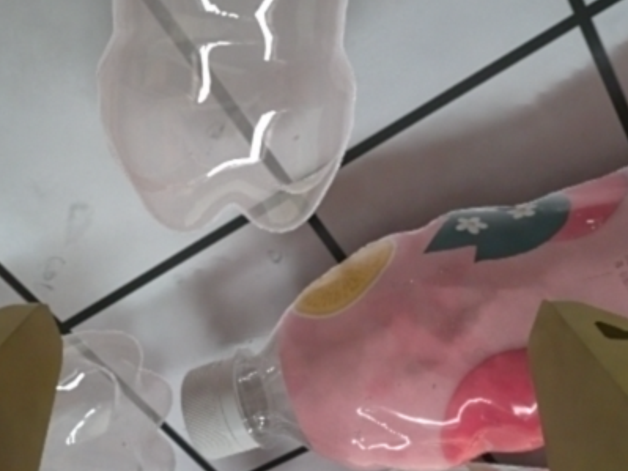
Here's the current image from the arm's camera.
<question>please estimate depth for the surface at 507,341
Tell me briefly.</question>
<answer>The surface at 507,341 sits 6.5 inches from the camera.</answer>
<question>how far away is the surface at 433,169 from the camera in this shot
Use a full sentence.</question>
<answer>Along the camera's viewing axis, the surface at 433,169 is 8.1 inches out.</answer>
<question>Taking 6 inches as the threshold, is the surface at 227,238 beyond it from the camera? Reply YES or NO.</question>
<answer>YES</answer>
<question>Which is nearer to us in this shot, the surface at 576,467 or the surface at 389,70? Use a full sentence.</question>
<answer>For the surface at 576,467 versus the surface at 389,70, closer to the camera is the surface at 576,467.</answer>
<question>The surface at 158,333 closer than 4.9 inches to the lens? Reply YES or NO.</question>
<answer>NO</answer>
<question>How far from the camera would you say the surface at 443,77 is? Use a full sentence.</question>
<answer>Measured from the camera, the surface at 443,77 is 7.6 inches away.</answer>
